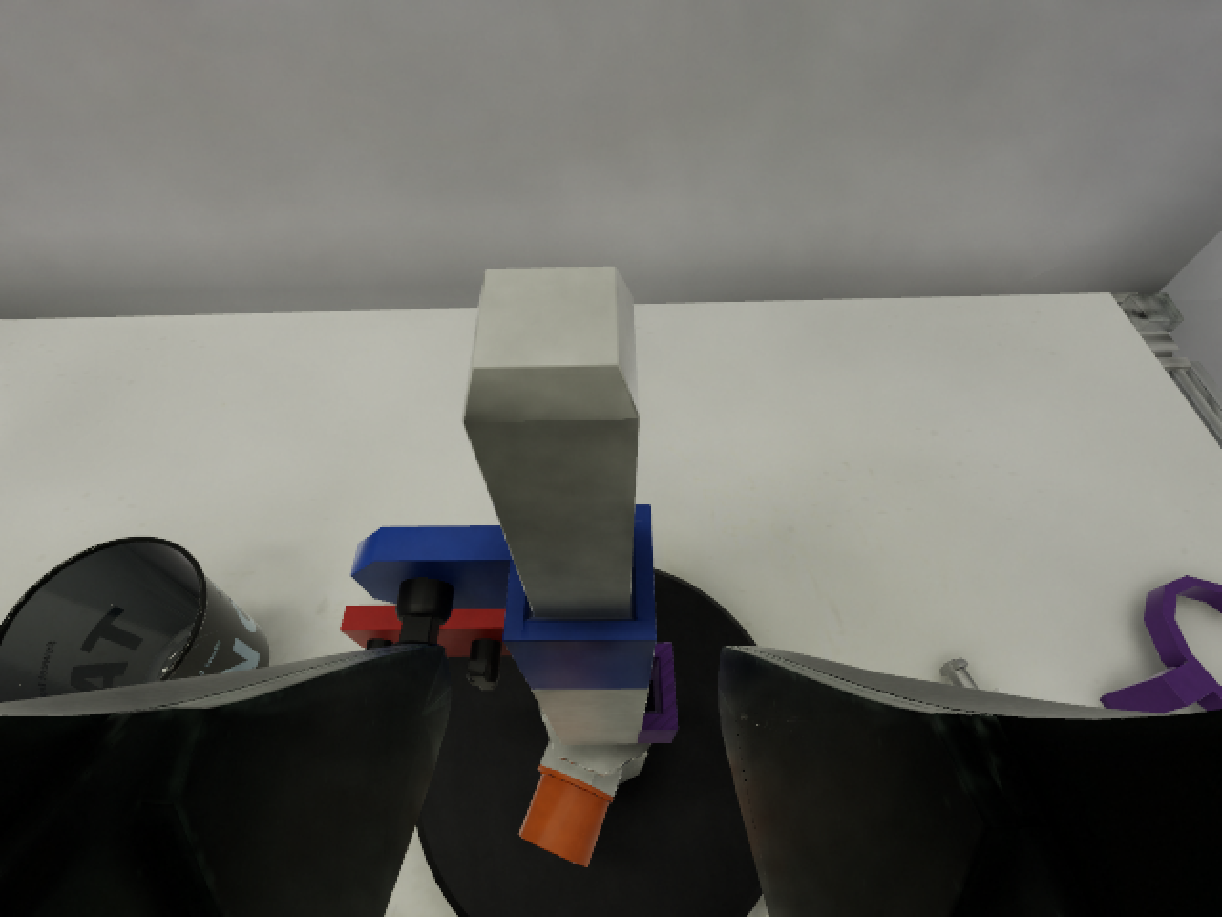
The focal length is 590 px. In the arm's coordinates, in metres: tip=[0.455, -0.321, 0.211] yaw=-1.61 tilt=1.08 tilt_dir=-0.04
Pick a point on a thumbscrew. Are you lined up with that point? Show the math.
Thumbscrew: at (571, 835)
Spot straight below the gripper: (602, 749)
Error right in the image ≈ -0.011 m
Error up in the image ≈ -0.026 m
Image right, in the arm's axes = (cos(yaw), sin(yaw)) = (cos(-1.61), sin(-1.61)) = (-0.039, -0.999)
Image up, in the arm's axes = (-sin(yaw), cos(yaw)) = (0.999, -0.039)
Move = error right · image right + error up · image up = -0.011 · (-0.039, -0.999) + (-0.026) · (0.999, -0.039) = (-0.026, 0.012) m
Goal = tip + move = (0.455, -0.321) + (-0.026, 0.012) = (0.429, -0.309) m
Distance to move = √((-0.026)² + 0.012²) = 0.029 m
Lined up (within 0.02 m)? 0.029 ≥ 0.02, so no
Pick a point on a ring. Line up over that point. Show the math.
Ring: at (1184, 677)
Spot straight below the gripper: (602, 749)
Error right in the image ≈ 0.300 m
Error up in the image ≈ 0.043 m
Image right, in the arm's axes = (cos(yaw), sin(yaw)) = (cos(-1.61), sin(-1.61)) = (-0.039, -0.999)
Image up, in the arm's axes = (-sin(yaw), cos(yaw)) = (0.999, -0.039)
Move = error right · image right + error up · image up = 0.300 · (-0.039, -0.999) + 0.043 · (0.999, -0.039) = (0.031, -0.301) m
Goal = tip + move = (0.455, -0.321) + (0.031, -0.301) = (0.486, -0.622) m
Distance to move = √(0.031² + (-0.301)²) = 0.303 m
Lined up before moving (within 0.02 m)? 0.303 ≥ 0.02, so no
